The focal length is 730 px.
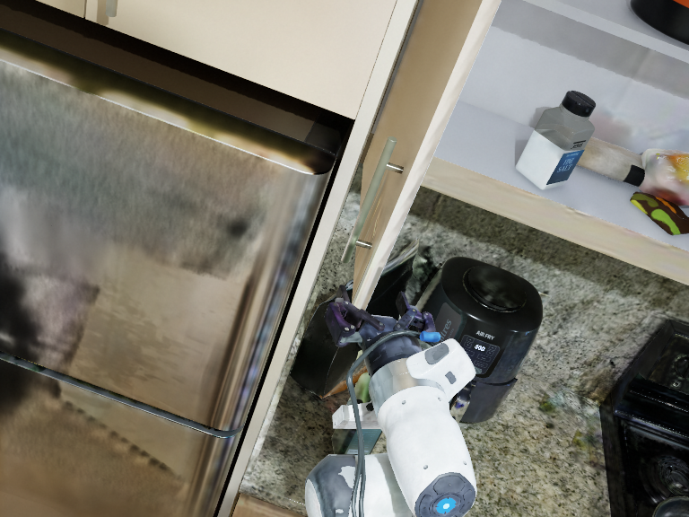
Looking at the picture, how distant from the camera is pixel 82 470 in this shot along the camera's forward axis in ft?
4.134

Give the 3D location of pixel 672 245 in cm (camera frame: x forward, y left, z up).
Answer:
(133.3, -59.7, 2.4)

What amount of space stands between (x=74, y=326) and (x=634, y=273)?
1.246 meters

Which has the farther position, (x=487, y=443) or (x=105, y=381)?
(x=487, y=443)

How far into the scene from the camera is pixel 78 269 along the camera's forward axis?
992mm

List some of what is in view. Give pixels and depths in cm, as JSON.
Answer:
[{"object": "fridge door", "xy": [157, 219], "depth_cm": 91.7}, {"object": "cabinet door", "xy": [410, 144], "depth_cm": 93.5}]

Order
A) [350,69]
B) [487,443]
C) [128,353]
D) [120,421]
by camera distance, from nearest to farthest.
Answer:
[350,69], [128,353], [120,421], [487,443]

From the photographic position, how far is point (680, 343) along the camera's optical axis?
170.1 cm

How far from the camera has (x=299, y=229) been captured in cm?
89.5

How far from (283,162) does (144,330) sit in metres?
0.357

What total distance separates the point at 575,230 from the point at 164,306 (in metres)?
0.768

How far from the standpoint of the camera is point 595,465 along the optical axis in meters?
1.773

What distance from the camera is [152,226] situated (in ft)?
3.035

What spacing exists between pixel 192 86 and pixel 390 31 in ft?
0.883

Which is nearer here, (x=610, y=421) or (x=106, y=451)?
(x=106, y=451)

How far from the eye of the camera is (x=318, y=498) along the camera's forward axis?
0.828m

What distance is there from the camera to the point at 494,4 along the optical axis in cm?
76.0

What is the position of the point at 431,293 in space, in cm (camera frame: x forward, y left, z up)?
(164.9, -19.7, -7.8)
